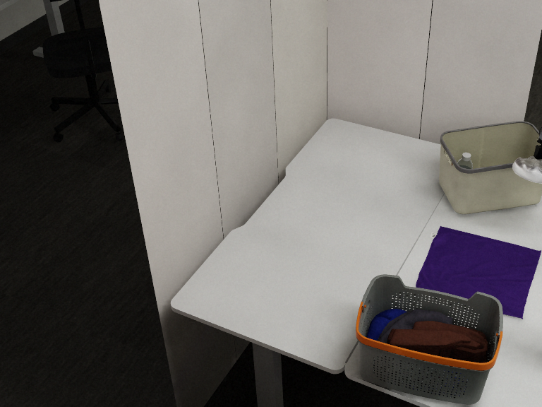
How far from the camera would you say the grey perforated laundry basket at [394, 285] is, in meters? Leave out the unit.

2.20

What's the distance to the point at [188, 287] from the camera position, in meters? Leave out the unit.

2.46

Now find how far the grey perforated laundry basket at [394, 285] is from the point at [401, 73]. Give it in meters. Leave out the unit.

1.09

What's the straight distance from the point at [480, 65] over to the point at [507, 86], in meters? Leave out the unit.

0.13

The point at [188, 287] is how far from the point at [269, 298], in meters? Leave out the unit.

0.27

what is distance of the point at [480, 65] to the camera
Give it in meters. Leave out the unit.

2.84

Can you tell how far the point at [427, 75] is from the camera, in meters? Leave out the unit.

2.94

How far off is the point at [380, 11] from whoever took this picture, in meters? Leave out the unit.

2.85

